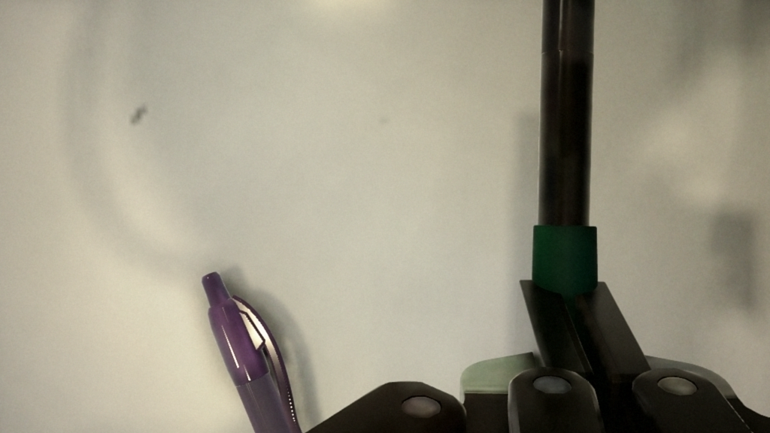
Q1. Does reaching the purple pen mean moving the hand left or right?
A1. Left.

Q2. Forward gap along the gripper's axis between gripper tips and the purple pen? A rough figure will do. Write numbers in words.
A2. Three inches.

